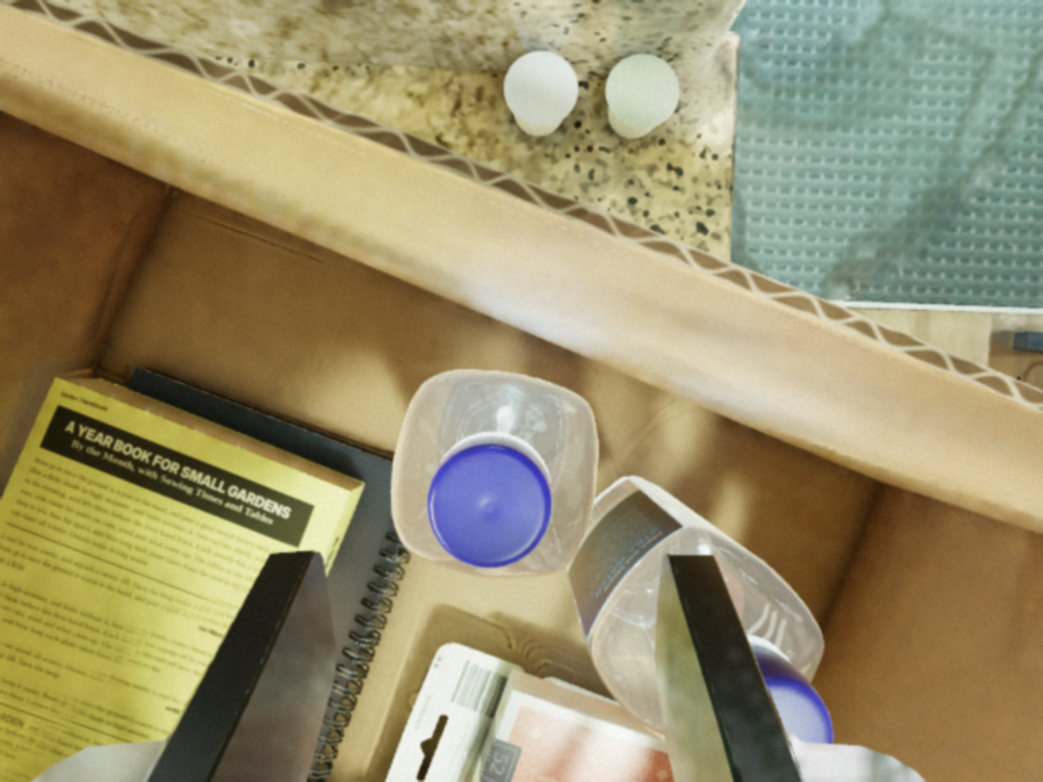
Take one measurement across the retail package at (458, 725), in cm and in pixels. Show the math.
Real span ≈ 3.7 cm
Opposite edges: (413, 707), (487, 738)
Span in pixels = sqrt((487 - 413)^2 + (738 - 707)^2) = 80 px
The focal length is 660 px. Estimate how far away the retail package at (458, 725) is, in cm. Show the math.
Distance from the camera = focal length * real span / span in pixels = 660 * 3.7 / 80 = 30.5 cm
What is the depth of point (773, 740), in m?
0.06
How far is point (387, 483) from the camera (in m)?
0.32
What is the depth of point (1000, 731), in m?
0.22
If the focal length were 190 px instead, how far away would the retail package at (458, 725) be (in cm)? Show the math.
Distance from the camera = focal length * real span / span in pixels = 190 * 3.7 / 80 = 8.8 cm
